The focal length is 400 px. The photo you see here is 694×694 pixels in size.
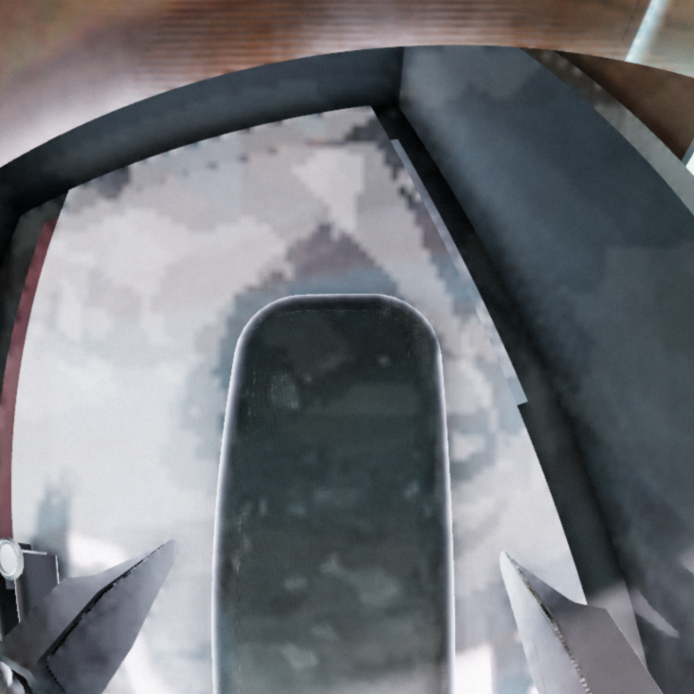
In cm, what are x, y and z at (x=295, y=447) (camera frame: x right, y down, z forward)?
(-1.3, 2.5, 9.9)

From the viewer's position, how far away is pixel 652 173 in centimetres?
7.4

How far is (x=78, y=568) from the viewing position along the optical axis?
11.5 centimetres

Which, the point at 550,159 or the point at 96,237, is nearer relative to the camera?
the point at 550,159

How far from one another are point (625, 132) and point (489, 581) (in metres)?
0.14

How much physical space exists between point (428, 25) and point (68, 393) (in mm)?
186

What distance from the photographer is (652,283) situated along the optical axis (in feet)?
0.28

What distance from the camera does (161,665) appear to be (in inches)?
3.91

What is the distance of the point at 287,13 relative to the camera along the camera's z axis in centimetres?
3.4

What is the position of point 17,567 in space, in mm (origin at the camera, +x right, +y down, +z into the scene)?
(-118, 77, 93)

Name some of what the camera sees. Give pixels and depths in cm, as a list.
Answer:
- black glasses case [312, 422]: 10.1 cm

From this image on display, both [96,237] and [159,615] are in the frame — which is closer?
[159,615]

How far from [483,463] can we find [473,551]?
30mm

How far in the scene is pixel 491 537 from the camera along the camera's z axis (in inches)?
4.52

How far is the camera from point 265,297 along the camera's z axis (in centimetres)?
16.4

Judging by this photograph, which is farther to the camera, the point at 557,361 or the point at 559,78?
the point at 557,361

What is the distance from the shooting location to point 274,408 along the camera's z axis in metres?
0.10

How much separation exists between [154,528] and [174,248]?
12.8 centimetres
